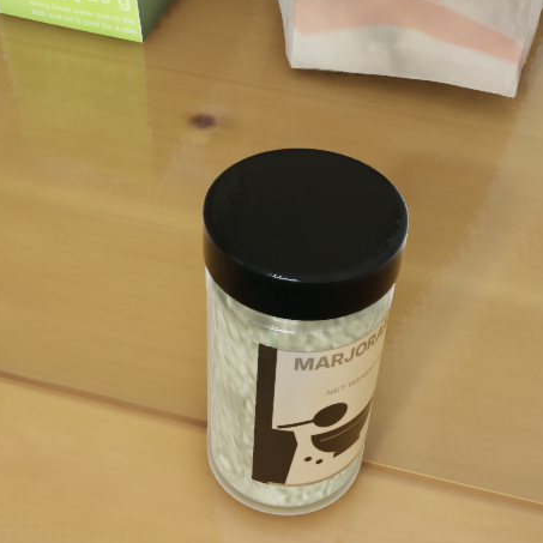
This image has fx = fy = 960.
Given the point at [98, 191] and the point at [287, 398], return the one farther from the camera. The point at [98, 191].
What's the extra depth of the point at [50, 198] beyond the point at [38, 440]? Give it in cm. About 6.3 centimeters.
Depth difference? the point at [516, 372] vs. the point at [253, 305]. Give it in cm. About 9.1 centimeters.
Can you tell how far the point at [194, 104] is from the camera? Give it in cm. About 37.0 centimeters.
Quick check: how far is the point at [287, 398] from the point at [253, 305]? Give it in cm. About 3.0 centimeters.
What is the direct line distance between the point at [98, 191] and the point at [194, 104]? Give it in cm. About 5.7 centimeters.
